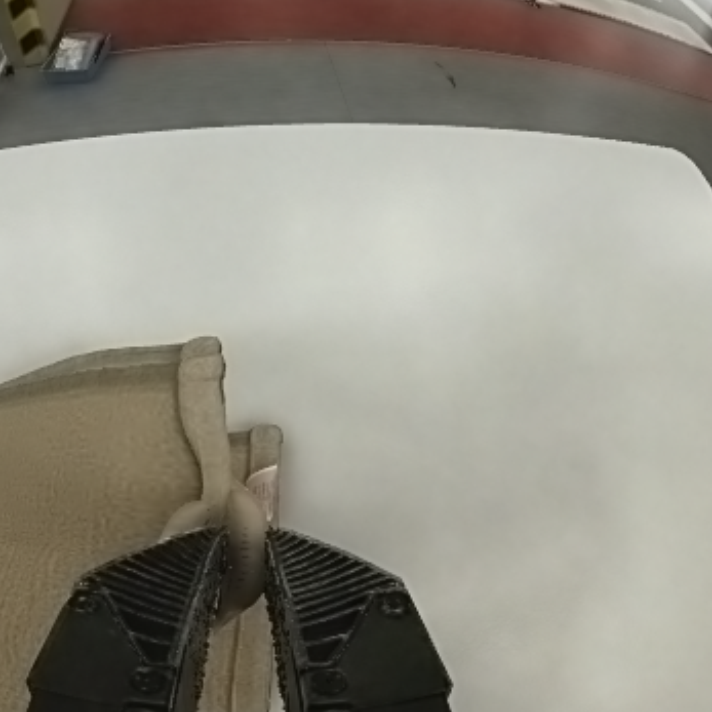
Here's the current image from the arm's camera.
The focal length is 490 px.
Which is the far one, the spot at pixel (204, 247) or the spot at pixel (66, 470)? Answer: the spot at pixel (204, 247)
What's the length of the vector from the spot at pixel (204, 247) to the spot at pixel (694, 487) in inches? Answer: 16.1 inches
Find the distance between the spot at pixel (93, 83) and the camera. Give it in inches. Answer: 56.0 inches
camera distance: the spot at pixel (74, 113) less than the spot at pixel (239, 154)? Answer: no
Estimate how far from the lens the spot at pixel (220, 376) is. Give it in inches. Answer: 6.1 inches
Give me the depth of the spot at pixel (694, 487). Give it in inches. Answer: 12.2 inches
